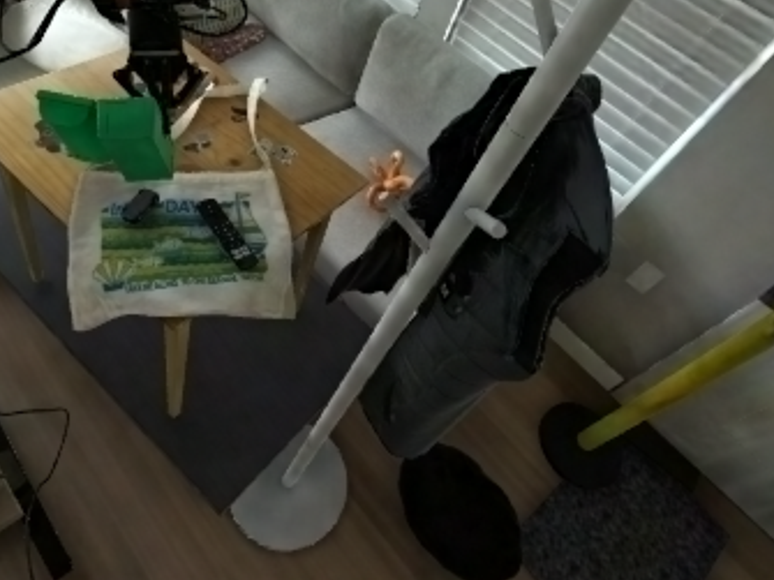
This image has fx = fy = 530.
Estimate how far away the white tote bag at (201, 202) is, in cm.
87.7
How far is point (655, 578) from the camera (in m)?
1.665
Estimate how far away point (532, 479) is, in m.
1.776
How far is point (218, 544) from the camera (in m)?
1.449
